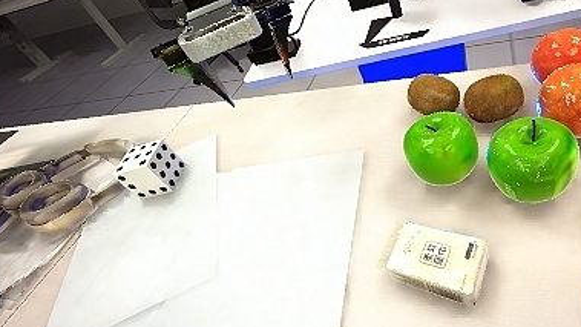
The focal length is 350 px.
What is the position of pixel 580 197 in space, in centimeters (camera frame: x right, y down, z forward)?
(28.3, 3.3, 27.8)

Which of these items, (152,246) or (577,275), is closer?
(577,275)

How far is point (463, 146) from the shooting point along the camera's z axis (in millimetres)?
311

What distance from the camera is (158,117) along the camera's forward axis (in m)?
0.82

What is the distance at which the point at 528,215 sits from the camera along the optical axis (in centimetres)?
29.3

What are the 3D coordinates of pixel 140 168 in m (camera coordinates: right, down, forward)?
(-0.190, 0.004, 0.558)

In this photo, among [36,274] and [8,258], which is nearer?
[36,274]

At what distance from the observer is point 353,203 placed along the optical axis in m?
0.40

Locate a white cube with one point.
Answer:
(155, 172)

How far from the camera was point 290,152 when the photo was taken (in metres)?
0.54

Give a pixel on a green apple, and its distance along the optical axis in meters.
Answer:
[446,158], 0.314 meters

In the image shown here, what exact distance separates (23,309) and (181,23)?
0.41 meters

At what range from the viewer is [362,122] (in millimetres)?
510

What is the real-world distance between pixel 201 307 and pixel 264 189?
0.16 meters

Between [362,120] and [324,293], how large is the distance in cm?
26.7

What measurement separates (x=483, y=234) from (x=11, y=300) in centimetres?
60.4

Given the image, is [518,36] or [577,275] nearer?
[577,275]

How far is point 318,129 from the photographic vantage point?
1.788 feet

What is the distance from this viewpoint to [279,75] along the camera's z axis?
2.446ft

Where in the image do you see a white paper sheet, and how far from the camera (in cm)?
(284,290), 36.9 cm
